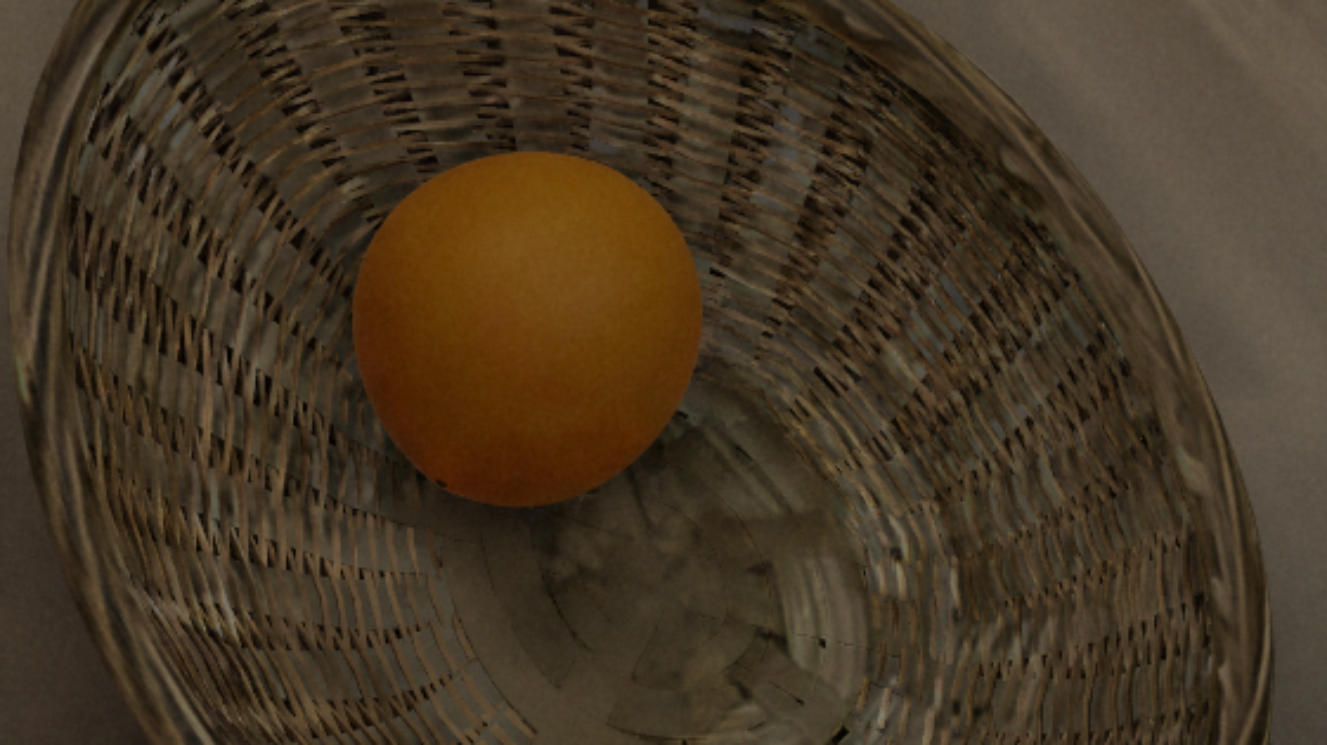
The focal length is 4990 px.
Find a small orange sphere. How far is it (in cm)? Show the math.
Position in the image: (540, 348)
Endpoints: (527, 151), (527, 506)
Span in the image = 506 - 151 = 355 px
Actual span ≈ 5.8 cm
Distance from the camera = focal length × actual span / span in the image = 4990 × 5.8 / 355 = 81.5 cm
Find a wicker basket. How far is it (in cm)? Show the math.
Position in the image: (720, 649)
Endpoints: (7, 299), (1163, 299)
Span in the image = 1163 - 7 = 1156 px
Actual span ≈ 18.3 cm
Distance from the camera = focal length × actual span / span in the image = 4990 × 18.3 / 1156 = 79.0 cm
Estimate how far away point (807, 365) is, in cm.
84.5
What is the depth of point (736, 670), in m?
0.824
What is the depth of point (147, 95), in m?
0.815
